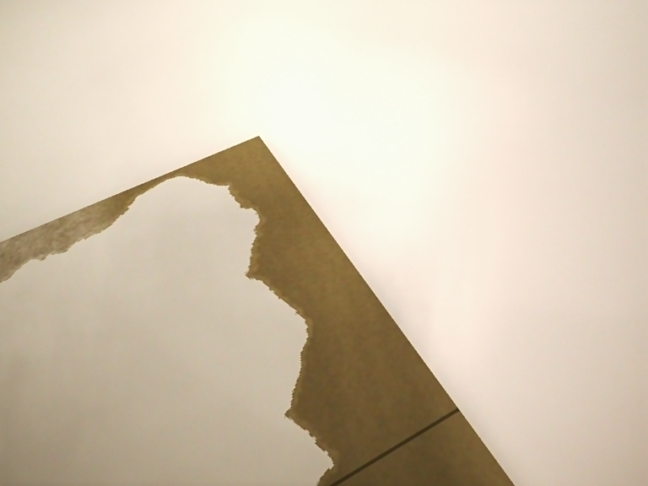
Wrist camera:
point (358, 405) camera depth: 17 centimeters
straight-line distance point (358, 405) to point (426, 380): 3 centimeters
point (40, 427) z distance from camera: 18 centimeters
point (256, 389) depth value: 18 centimeters
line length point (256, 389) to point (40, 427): 8 centimeters
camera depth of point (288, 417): 17 centimeters
